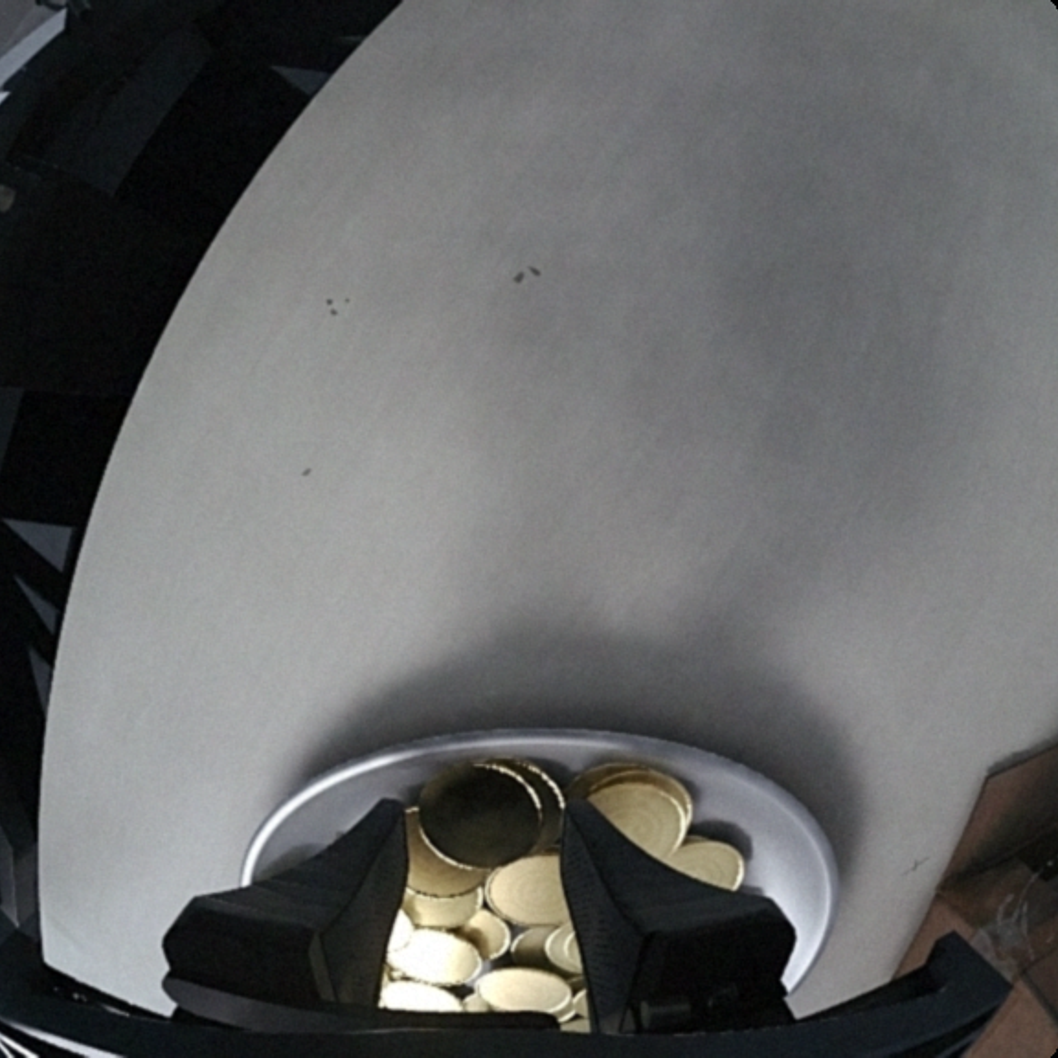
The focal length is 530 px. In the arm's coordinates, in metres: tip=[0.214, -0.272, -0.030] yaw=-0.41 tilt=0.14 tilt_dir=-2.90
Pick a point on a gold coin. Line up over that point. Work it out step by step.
Gold coin: at (469, 823)
Spot straight below the gripper: (487, 819)
Offset right in the picture: about -0.005 m
Offset up in the picture: about -0.002 m
Picture right, in the arm's axes = (cos(yaw), sin(yaw)) = (cos(-0.41), sin(-0.41)) = (0.917, -0.399)
Picture up, in the arm's axes = (-sin(yaw), cos(yaw)) = (0.399, 0.917)
Move = offset right * picture right + offset up * picture up = -0.005 * (0.917, -0.399) + (-0.002) * (0.399, 0.917) = (-0.005, 0.000) m
New position = tip + move = (0.214, -0.272) + (-0.005, 0.000) = (0.209, -0.272) m
Distance to move = sqrt((-0.005)^2 + 0.000^2) = 0.005 m
Lined up before moving (within 0.02 m)? 0.005 < 0.02, so yes
